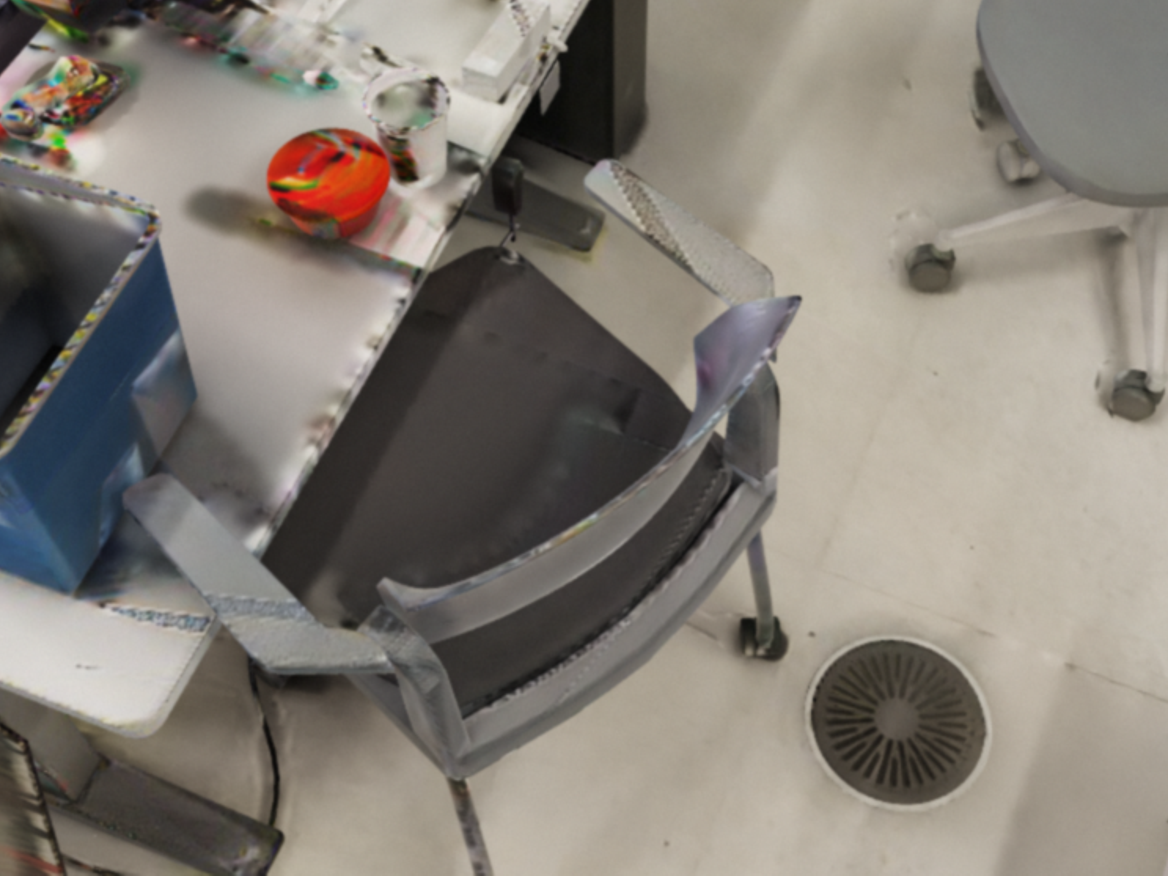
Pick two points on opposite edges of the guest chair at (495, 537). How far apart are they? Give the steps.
Physical span ≈ 54.6 cm
Edge pixels: (322, 673), (801, 297)
Span in pixels = √((801 − 322)² + (673 − 297)²) = 609 px
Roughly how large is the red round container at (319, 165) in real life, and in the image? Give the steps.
Physical span ≈ 12.7 cm
Edge pixels: (292, 140), (372, 220)
Span in pixels = √((372 − 292)² + (220 − 140)²) = 113 px
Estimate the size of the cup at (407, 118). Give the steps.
Physical span ≈ 13.3 cm
Edge pixels: (407, 67), (407, 186)
Span in pixels = 186 − 67 = 119 px
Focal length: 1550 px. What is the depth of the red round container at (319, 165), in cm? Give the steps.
Distance from the camera = focal length × physical span / span in pixels = 1550 × 12.7 / 113 = 174.2 cm
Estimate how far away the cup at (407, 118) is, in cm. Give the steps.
Distance from the camera = focal length × physical span / span in pixels = 1550 × 13.3 / 119 = 173.2 cm
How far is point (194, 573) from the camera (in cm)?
140.9
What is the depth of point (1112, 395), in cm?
228.5
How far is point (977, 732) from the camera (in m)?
2.04
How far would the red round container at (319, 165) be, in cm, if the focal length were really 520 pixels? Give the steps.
Distance from the camera = focal length × physical span / span in pixels = 520 × 12.7 / 113 = 58.4 cm
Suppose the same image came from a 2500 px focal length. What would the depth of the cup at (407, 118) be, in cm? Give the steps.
Distance from the camera = focal length × physical span / span in pixels = 2500 × 13.3 / 119 = 279.4 cm
